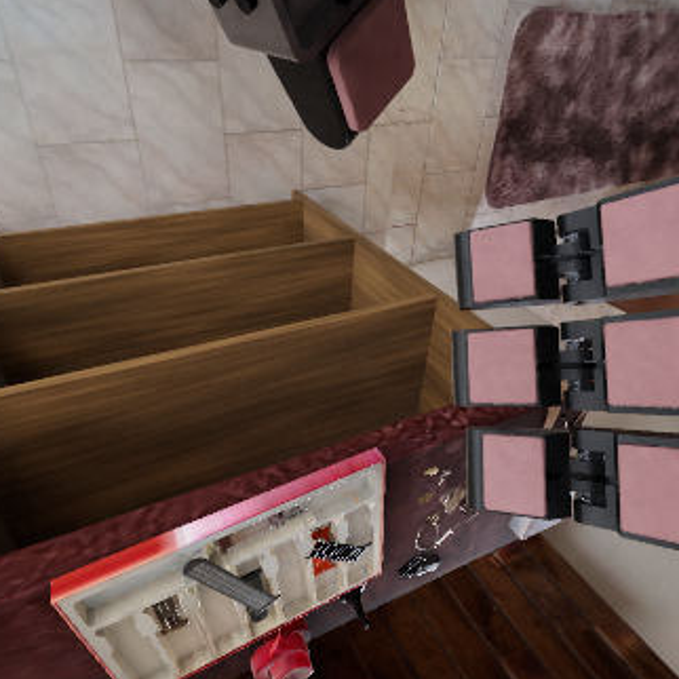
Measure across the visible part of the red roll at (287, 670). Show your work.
Actual span ≈ 4.9 cm
Edges: (272, 677), (311, 662)
Span in pixels = √((311 − 272)² + (677 − 662)²) = 42 px
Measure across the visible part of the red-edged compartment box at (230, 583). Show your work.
Actual span ≈ 32.5 cm
Edges: (85, 645), (383, 520)
Span in pixels = √((383 − 85)² + (645 − 520)²) = 323 px
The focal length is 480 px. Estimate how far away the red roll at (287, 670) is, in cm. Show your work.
Distance from the camera = focal length × actual span / span in pixels = 480 × 4.9 / 42 = 56.0 cm
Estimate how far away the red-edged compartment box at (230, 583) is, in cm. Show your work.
Distance from the camera = focal length × actual span / span in pixels = 480 × 32.5 / 323 = 48.3 cm
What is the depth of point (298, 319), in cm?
121.8
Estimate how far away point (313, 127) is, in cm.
11.6
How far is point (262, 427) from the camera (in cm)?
89.5
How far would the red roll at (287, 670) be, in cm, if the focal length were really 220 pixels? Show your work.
Distance from the camera = focal length × actual span / span in pixels = 220 × 4.9 / 42 = 25.7 cm
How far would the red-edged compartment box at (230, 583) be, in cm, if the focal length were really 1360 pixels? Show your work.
Distance from the camera = focal length × actual span / span in pixels = 1360 × 32.5 / 323 = 136.8 cm
